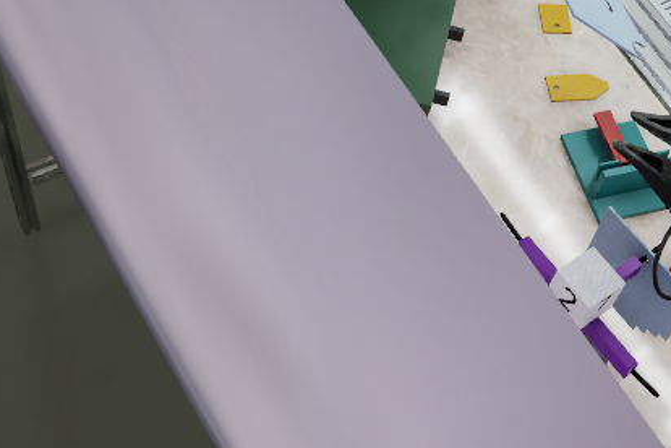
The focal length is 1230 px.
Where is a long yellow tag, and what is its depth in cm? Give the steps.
Location: (572, 88)
Opposite edges: (547, 89), (607, 85)
Apparent size = sqrt((607 - 547)^2 + (89 - 85)^2) = 60 px
Real size ≈ 8.6 cm
Depth = focal length * real size / apparent size = 1230 * 8.6 / 60 = 176.3 cm
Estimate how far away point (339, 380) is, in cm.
87.7
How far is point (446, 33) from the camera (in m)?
1.584
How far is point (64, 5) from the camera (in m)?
1.147
